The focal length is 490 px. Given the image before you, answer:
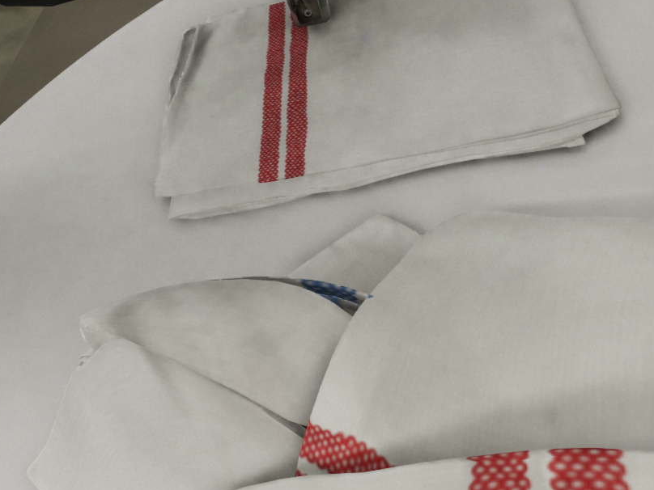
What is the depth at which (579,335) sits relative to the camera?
0.114 meters

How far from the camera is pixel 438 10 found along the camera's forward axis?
0.904ft

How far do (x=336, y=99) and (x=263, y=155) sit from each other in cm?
4.9

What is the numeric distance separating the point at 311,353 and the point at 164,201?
17.7cm

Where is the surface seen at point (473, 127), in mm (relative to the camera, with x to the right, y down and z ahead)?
(68, -55, 234)

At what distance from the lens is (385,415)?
11.2cm

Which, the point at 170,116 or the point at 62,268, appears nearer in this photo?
the point at 62,268

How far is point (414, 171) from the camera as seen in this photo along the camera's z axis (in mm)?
239

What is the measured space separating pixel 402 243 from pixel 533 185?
6.4 cm

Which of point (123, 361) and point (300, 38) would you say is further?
point (300, 38)

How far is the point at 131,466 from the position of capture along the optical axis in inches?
5.72

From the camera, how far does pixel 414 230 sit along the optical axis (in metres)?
0.216

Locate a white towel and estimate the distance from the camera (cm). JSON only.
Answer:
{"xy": [320, 89], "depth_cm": 27.0}

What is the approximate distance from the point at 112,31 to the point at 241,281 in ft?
6.132

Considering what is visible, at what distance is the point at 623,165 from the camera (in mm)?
216

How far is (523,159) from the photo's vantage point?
0.228 metres

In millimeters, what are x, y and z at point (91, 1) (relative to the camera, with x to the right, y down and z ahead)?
(-883, -912, 1801)

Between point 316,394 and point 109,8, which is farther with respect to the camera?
point 109,8
